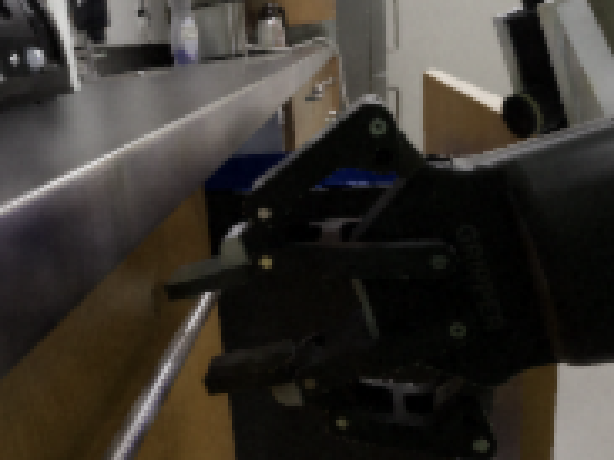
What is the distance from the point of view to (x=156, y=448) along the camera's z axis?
274 millimetres

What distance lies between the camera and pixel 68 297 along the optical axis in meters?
0.136

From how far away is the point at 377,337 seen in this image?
20.9 cm

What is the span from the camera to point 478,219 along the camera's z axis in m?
0.192

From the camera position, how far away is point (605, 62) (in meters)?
0.240

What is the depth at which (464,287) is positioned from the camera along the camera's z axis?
7.89 inches

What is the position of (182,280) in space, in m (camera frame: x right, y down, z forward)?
(-0.054, 0.020, 0.209)

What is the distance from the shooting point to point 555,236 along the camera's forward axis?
0.171 meters

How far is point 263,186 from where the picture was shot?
0.190 m

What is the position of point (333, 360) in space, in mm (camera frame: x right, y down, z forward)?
(4, 48, 211)

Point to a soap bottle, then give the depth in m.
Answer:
[189,55], 1.723 m
